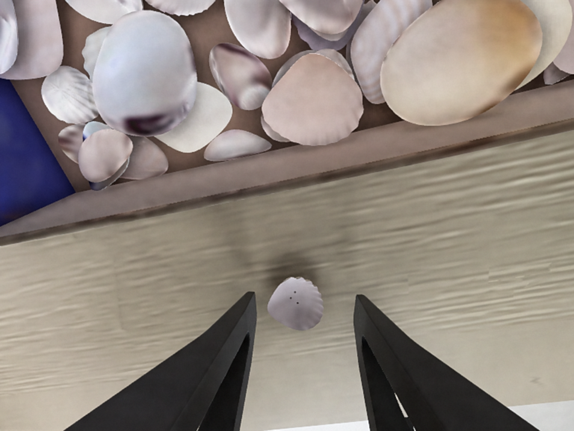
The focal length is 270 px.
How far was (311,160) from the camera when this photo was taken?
0.065 meters

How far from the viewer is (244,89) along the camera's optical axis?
8.0 cm

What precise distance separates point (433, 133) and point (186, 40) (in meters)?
0.069

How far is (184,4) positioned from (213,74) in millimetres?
17

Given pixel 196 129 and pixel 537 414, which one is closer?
pixel 196 129

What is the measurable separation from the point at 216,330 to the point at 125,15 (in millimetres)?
88

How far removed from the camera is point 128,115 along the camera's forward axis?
3.02 inches

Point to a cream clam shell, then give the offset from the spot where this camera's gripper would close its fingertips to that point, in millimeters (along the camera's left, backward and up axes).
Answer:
(481, 66), offset (-40, 43, 72)

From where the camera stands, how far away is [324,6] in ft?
0.213

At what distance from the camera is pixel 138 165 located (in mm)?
91

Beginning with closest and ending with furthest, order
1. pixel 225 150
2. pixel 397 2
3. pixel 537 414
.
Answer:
pixel 397 2, pixel 225 150, pixel 537 414

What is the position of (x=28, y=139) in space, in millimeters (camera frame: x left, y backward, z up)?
(83, -86, 24)

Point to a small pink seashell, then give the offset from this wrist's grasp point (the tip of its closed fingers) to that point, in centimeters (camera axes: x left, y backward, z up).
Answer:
(302, 303), offset (0.0, -1.1, -0.3)

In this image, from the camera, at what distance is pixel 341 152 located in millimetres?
66

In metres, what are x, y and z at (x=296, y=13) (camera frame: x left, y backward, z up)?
(-0.002, -0.066, 0.049)

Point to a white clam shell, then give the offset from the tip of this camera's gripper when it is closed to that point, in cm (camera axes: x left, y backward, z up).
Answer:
(133, 78), offset (4.9, 3.4, 7.3)

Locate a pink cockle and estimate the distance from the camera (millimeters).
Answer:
[303, 106], 75 millimeters

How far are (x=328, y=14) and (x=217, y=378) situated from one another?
0.092m

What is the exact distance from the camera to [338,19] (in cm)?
6.5

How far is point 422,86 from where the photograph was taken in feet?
0.226
